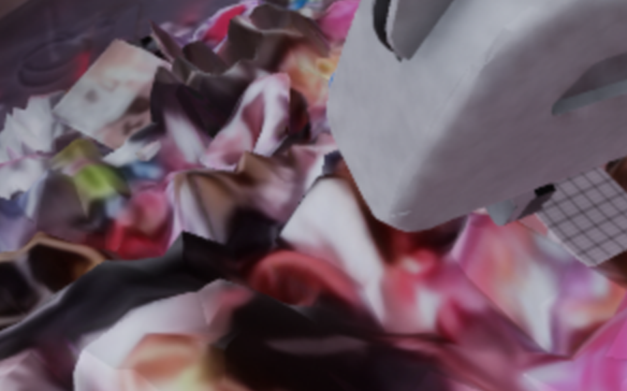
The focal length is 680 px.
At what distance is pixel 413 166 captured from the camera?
0.410 feet

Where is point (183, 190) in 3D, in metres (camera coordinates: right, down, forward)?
(-0.057, -0.004, 0.311)

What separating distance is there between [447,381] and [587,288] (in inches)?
2.77

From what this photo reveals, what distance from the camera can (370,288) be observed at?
0.838 feet

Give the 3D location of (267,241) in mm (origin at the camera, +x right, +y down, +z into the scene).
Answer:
(-19, 19, 300)

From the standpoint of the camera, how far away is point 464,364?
223mm

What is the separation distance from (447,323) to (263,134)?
0.149 m

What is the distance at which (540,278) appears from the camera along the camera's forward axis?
248 millimetres

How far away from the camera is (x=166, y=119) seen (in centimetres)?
38.0

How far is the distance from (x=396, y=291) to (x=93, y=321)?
0.103 m

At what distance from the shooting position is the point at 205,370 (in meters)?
0.191

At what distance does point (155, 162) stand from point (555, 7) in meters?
0.313

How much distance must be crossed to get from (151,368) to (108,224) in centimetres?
17.1

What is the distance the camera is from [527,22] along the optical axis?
0.316 feet

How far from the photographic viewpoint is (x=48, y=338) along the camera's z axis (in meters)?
0.246

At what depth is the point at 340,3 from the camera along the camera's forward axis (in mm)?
428

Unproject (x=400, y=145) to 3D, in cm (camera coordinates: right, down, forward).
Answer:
(1.6, -1.0, 12.6)
